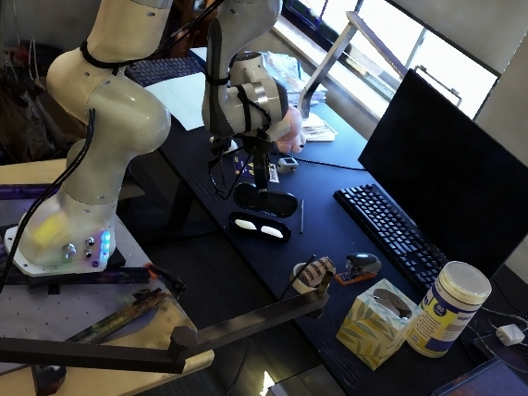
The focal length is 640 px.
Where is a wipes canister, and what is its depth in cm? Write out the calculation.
Position in the image: (456, 279)
Opposite edges: (415, 349), (475, 268)
Apparent size = √((475 - 415)² + (349 - 268)²) = 101 px
Real size ≈ 22.9 cm
Distance = focal length · real size / apparent size = 640 · 22.9 / 101 = 145.1 cm
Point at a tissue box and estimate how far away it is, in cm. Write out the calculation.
Position in the image: (376, 325)
Opposite edges: (353, 352), (402, 293)
Apparent size = √((402 - 353)² + (352 - 293)²) = 77 px
Real size ≈ 16.8 cm
Distance = focal length · real size / apparent size = 640 · 16.8 / 77 = 139.6 cm
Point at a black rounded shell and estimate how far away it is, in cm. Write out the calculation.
Position in the image: (284, 207)
Opposite edges: (234, 192), (296, 209)
Apparent size = √((296 - 234)² + (209 - 192)²) = 64 px
Real size ≈ 17.0 cm
Distance = focal length · real size / apparent size = 640 · 17.0 / 64 = 170.0 cm
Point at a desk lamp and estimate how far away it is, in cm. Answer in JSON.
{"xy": [364, 30], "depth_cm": 190.5}
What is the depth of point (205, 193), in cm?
171.1
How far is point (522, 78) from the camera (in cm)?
186.4
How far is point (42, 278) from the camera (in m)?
1.216
